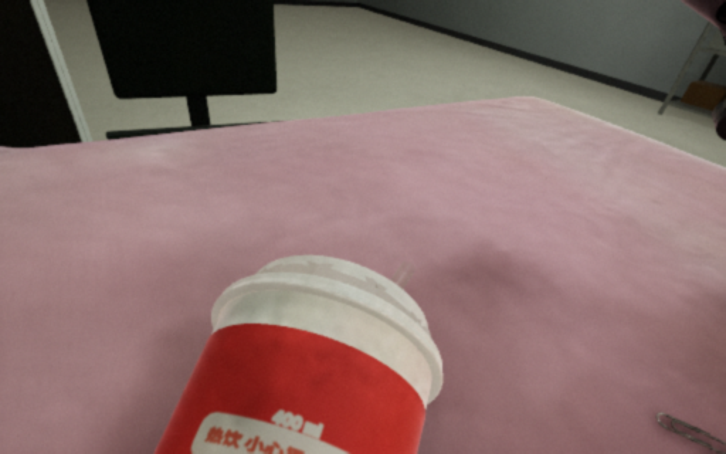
At what distance from the camera does the spot at (x=267, y=43) appear? 97.7 centimeters
At what distance from the camera does the spot at (x=416, y=386) appear? 10.7 centimeters
At what distance from the camera does the spot at (x=270, y=291) appear? 11.0 centimeters
At what distance from the camera does the spot at (x=328, y=334) appear? 9.9 centimeters
At what distance from the camera does the spot at (x=258, y=371) appear? 9.3 centimeters
At what distance from the camera does the spot at (x=409, y=440) appear? 10.0 centimeters
